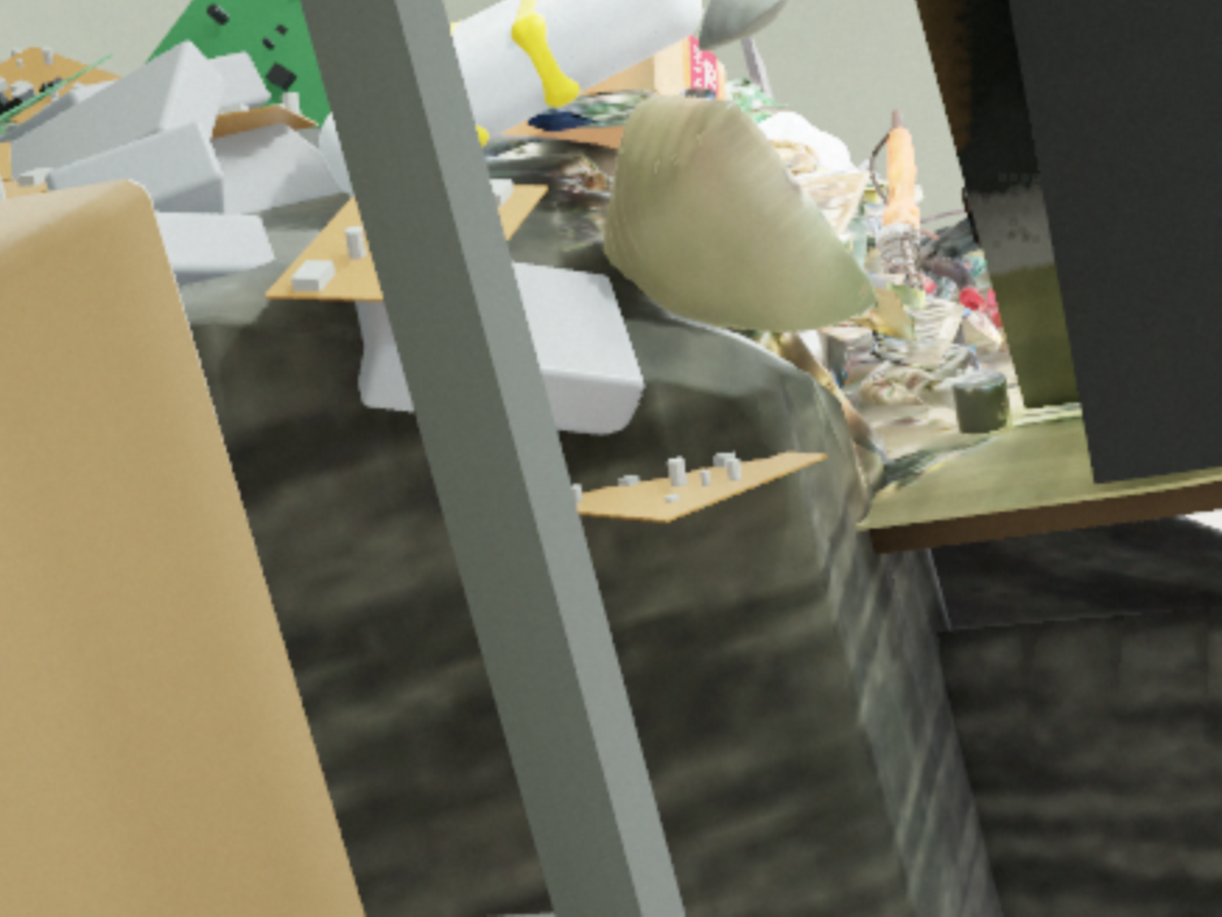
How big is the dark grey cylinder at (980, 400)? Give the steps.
Real span ≈ 4.9 cm
Edges: (976, 372), (986, 433)
Apparent span = √((986 - 976)² + (433 - 372)²) = 62 px
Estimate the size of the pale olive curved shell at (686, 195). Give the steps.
Real span ≈ 19.4 cm
Edges: (629, 117), (786, 332)
Apparent span = √((786 - 629)² + (332 - 117)²) = 266 px
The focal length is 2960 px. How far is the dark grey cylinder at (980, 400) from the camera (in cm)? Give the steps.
Distance = focal length · real span / apparent span = 2960 · 4.9 / 62 = 233.9 cm
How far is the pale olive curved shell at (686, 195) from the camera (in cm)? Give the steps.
Distance = focal length · real span / apparent span = 2960 · 19.4 / 266 = 215.9 cm
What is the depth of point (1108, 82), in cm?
204.3
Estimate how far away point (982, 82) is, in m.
2.179
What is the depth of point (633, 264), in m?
2.149
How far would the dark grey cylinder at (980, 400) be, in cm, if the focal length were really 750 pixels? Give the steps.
Distance = focal length · real span / apparent span = 750 · 4.9 / 62 = 59.3 cm
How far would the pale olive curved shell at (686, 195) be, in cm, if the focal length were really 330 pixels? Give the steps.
Distance = focal length · real span / apparent span = 330 · 19.4 / 266 = 24.1 cm
